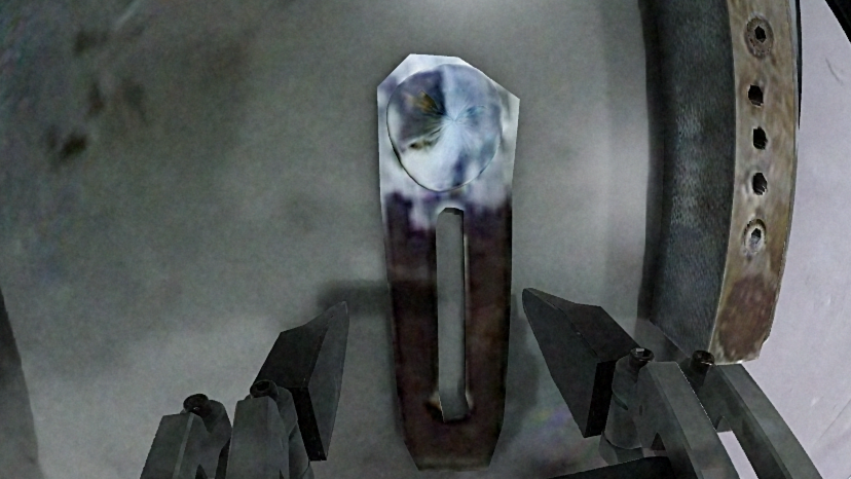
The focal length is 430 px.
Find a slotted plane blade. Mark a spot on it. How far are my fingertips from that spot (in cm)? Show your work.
Where the fingertips would meet: at (435, 301), depth ≈ 14.0 cm
Slotted plane blade: at (461, 115), depth ≈ 11.7 cm
Ahead = object depth - fingertip depth = 11.7 - 14.0 = -2.3 cm
Right of the fingertips ≈ 0.6 cm
Down from the fingertips ≈ -5.5 cm
Straight-line distance = √(ahead² + right² + down²) = √((-2.3)² + 0.6² + (-5.5)²) = 6.0 cm
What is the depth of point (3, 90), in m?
0.119
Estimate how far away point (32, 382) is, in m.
0.177
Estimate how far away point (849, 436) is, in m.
0.179
